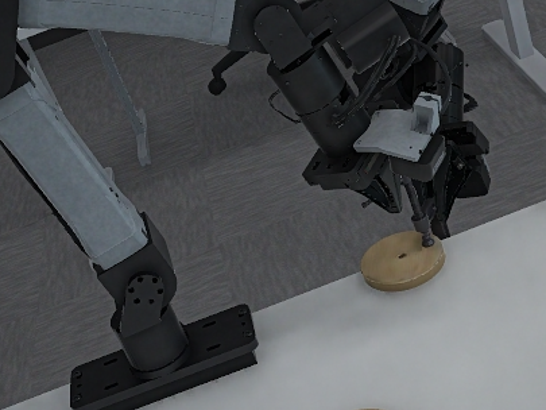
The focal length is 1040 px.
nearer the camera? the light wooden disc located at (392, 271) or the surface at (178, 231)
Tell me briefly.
The light wooden disc located at (392, 271), by the look of it.
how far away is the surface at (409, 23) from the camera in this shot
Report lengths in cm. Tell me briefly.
111.8 centimetres or so.
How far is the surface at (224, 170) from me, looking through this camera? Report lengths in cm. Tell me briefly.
Around 298.2 centimetres.
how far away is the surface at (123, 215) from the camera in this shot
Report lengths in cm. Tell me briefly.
Maybe 95.9 centimetres.
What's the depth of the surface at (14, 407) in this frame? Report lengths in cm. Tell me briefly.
112.6 centimetres or so.
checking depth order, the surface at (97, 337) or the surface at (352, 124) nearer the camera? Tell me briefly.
Should be the surface at (352, 124).
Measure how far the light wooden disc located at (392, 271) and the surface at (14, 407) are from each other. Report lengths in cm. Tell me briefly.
They're about 43.3 centimetres apart.
